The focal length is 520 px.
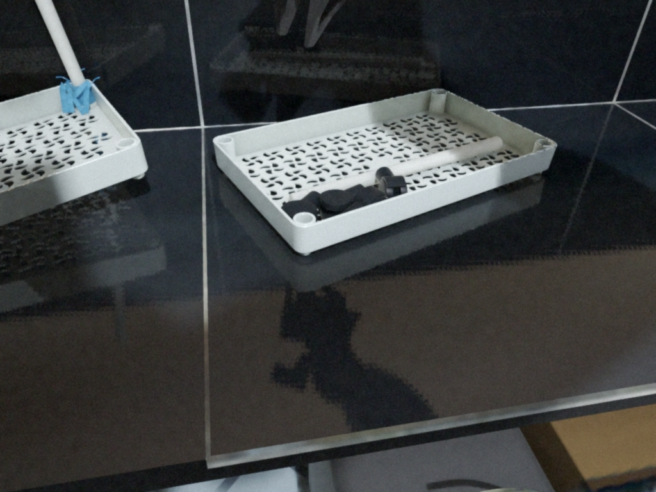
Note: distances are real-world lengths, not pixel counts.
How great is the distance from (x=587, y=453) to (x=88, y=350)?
667 millimetres

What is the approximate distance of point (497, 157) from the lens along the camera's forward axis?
608 mm

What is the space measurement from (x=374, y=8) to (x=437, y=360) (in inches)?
17.82

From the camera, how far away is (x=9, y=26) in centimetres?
56.8

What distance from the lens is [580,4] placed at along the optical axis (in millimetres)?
679

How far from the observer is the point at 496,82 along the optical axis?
723 millimetres

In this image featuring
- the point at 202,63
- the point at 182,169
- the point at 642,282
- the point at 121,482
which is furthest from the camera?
the point at 202,63

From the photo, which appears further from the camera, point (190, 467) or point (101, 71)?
point (101, 71)

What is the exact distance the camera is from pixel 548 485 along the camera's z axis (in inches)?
28.48

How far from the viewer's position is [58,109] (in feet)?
1.970

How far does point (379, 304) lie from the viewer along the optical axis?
41.6cm

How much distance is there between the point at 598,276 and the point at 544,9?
1.322 feet

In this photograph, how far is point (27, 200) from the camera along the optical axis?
0.441 metres

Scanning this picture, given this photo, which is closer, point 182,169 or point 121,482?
point 121,482

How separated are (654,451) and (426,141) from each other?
1.763 ft

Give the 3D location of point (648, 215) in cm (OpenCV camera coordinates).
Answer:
(32.7, -3.1, 53.1)

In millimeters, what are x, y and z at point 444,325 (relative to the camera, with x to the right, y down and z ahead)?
(89, 61, 400)
